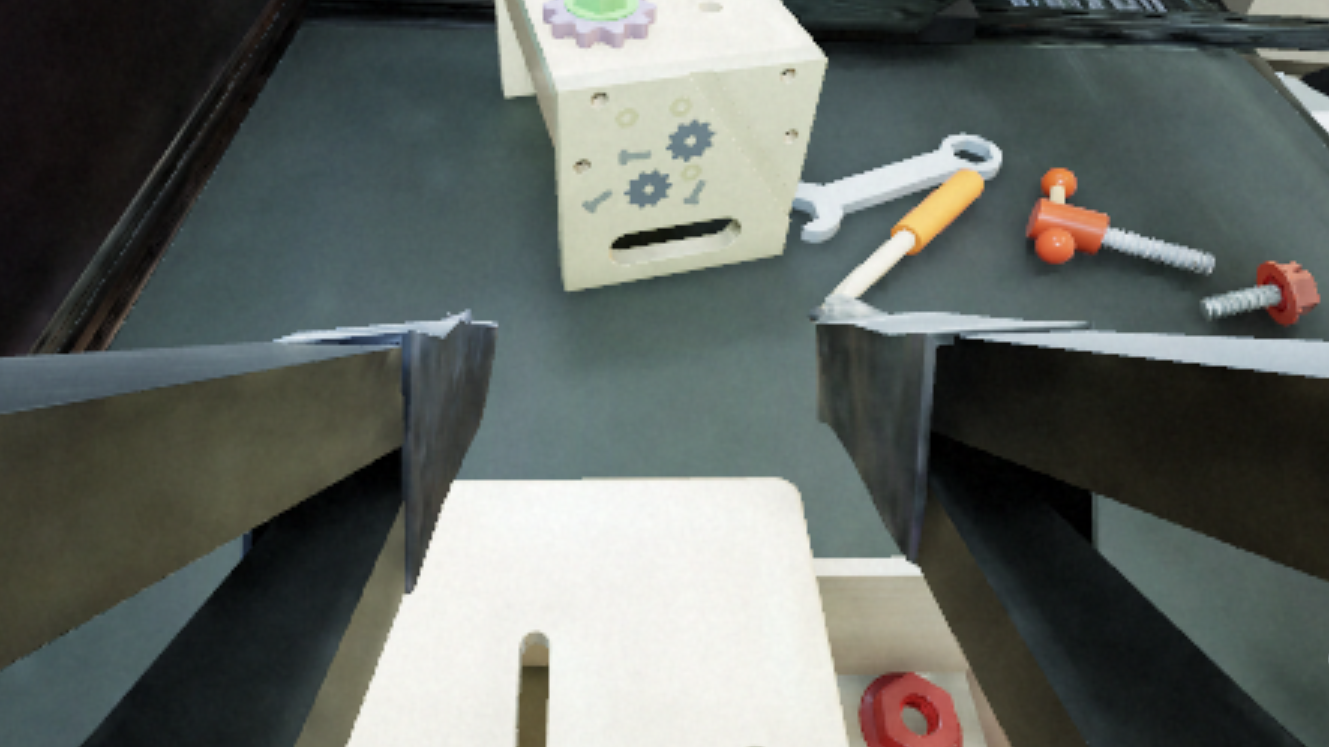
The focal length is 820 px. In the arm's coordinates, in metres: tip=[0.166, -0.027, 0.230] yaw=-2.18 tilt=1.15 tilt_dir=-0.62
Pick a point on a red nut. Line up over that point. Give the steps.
Red nut: pixel (886, 736)
Going straight down, the gripper lands at: (625, 692)
Error right in the image ≈ 0.088 m
Error up in the image ≈ 0.014 m, ignoring height (the point only appears below the landing spot because of the viewpoint)
Image right, in the arm's axes = (cos(yaw), sin(yaw)) = (cos(-2.18), sin(-2.18)) = (-0.572, -0.820)
Image up, in the arm's axes = (-sin(yaw), cos(yaw)) = (0.820, -0.572)
Move = error right · image right + error up · image up = 0.088 · (-0.572, -0.820) + 0.014 · (0.820, -0.572) = (-0.039, -0.080) m
Goal = tip + move = (0.166, -0.027) + (-0.039, -0.080) = (0.127, -0.107) m
Length of the move = √((-0.039)² + (-0.080)²) = 0.089 m
Lined up before moving (within 0.02 m)? 0.089 ≥ 0.02, so no
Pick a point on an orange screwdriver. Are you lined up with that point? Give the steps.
Orange screwdriver: pixel (931, 208)
Going straight down, the gripper lands at: (625, 692)
Error right in the image ≈ 0.178 m
Error up in the image ≈ 0.290 m
Image right, in the arm's axes = (cos(yaw), sin(yaw)) = (cos(-2.18), sin(-2.18)) = (-0.572, -0.820)
Image up, in the arm's axes = (-sin(yaw), cos(yaw)) = (0.820, -0.572)
Move = error right · image right + error up · image up = 0.178 · (-0.572, -0.820) + 0.290 · (0.820, -0.572) = (0.136, -0.312) m
Goal = tip + move = (0.166, -0.027) + (0.136, -0.312) = (0.302, -0.339) m
Length of the move = √(0.136² + (-0.312)²) = 0.340 m
Lined up (within 0.02 m)? 0.340 ≥ 0.02, so no
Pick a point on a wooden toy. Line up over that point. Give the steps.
Wooden toy: pixel (742, 136)
Going straight down, the gripper lands at: (625, 692)
Error right in the image ≈ 0.058 m
Error up in the image ≈ 0.260 m
Image right, in the arm's axes = (cos(yaw), sin(yaw)) = (cos(-2.18), sin(-2.18)) = (-0.572, -0.820)
Image up, in the arm's axes = (-sin(yaw), cos(yaw)) = (0.820, -0.572)
Move = error right · image right + error up · image up = 0.058 · (-0.572, -0.820) + 0.260 · (0.820, -0.572) = (0.180, -0.196) m
Goal = tip + move = (0.166, -0.027) + (0.180, -0.196) = (0.346, -0.223) m
Length of the move = √(0.180² + (-0.196)²) = 0.266 m
Lined up before moving (within 0.02 m)? 0.266 ≥ 0.02, so no
